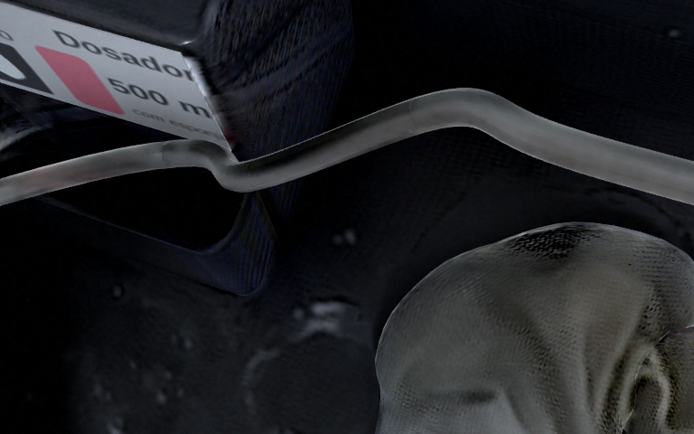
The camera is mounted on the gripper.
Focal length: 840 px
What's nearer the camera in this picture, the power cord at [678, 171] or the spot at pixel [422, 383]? The power cord at [678, 171] sits closer.
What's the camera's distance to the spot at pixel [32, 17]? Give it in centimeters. About 19.0 cm.
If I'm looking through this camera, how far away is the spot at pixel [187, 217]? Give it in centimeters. Maybe 30.0 cm.
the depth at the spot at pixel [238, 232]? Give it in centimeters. Roughly 24.5 cm from the viewpoint.
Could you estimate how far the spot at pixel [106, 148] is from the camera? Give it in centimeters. Depth: 27.5 cm.
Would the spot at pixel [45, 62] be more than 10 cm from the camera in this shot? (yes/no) yes
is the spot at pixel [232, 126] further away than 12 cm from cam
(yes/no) yes
